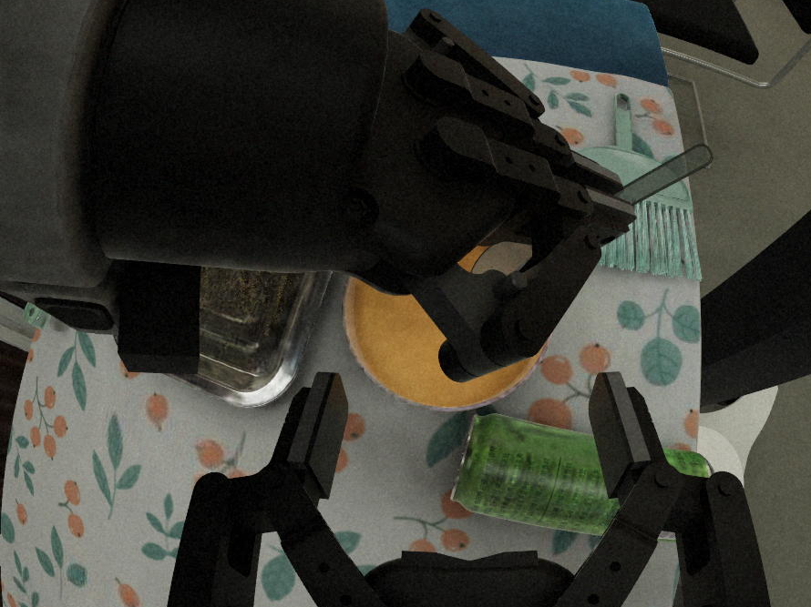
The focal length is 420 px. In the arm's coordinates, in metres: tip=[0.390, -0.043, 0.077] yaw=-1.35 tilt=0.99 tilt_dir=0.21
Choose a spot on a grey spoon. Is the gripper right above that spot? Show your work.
Grey spoon: pixel (696, 159)
Spot straight below the gripper: (465, 403)
Gap right in the image: about 0.090 m
Gap up in the image: about 0.076 m
Image right, in the arm's axes = (cos(yaw), sin(yaw)) = (cos(-1.35), sin(-1.35)) = (0.219, -0.976)
Image up, in the arm's axes = (-sin(yaw), cos(yaw)) = (0.976, 0.219)
Move = gap right * image right + gap up * image up = 0.090 * (0.219, -0.976) + 0.076 * (0.976, 0.219) = (0.094, -0.071) m
Target = tip + move = (0.390, -0.043) + (0.094, -0.071) = (0.484, -0.114) m
Distance to move = sqrt(0.094^2 + (-0.071)^2) = 0.118 m
Lined up (within 0.02 m)? 0.118 >= 0.02, so no
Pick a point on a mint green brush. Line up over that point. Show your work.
Mint green brush: pixel (658, 242)
Spot straight below the gripper: (465, 403)
Gap right in the image: about 0.150 m
Gap up in the image: about 0.120 m
Image right, in the arm's axes = (cos(yaw), sin(yaw)) = (cos(-1.35), sin(-1.35)) = (0.219, -0.976)
Image up, in the arm's axes = (-sin(yaw), cos(yaw)) = (0.976, 0.219)
Move = gap right * image right + gap up * image up = 0.150 * (0.219, -0.976) + 0.120 * (0.976, 0.219) = (0.150, -0.120) m
Target = tip + move = (0.390, -0.043) + (0.150, -0.120) = (0.540, -0.163) m
Distance to move = sqrt(0.150^2 + (-0.120)^2) = 0.192 m
Lined up before the move (within 0.02 m)? 0.192 >= 0.02, so no
